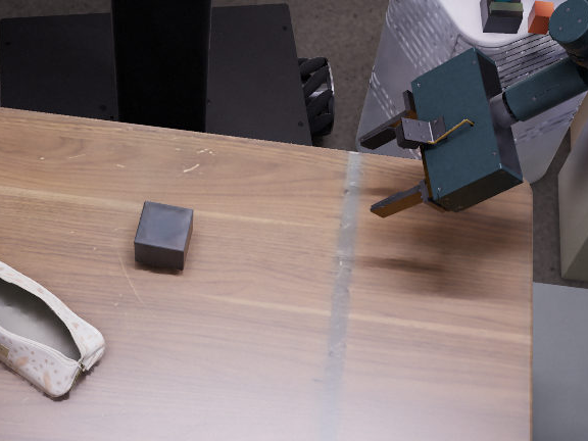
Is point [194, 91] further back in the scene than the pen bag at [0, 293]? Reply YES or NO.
YES
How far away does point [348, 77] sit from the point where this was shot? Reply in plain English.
Relative to the camera, point [348, 77] sits at a depth of 261 centimeters.
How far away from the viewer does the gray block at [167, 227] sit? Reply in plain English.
From the look of it, the gray block at [167, 227] is 135 centimeters from the camera.
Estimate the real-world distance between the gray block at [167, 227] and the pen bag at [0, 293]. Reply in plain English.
A straight line from the gray block at [167, 227] to the pen bag at [0, 293] would be 20 centimeters long.
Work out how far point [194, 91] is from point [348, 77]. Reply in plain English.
A straight line from point [194, 91] to point [348, 77] would be 79 centimeters long.
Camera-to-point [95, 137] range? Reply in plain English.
The estimated depth of point [95, 137] from the camera is 146 centimeters.
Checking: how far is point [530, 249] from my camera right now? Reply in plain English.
Along the camera's viewing axis, point [530, 249] is 143 centimeters out.
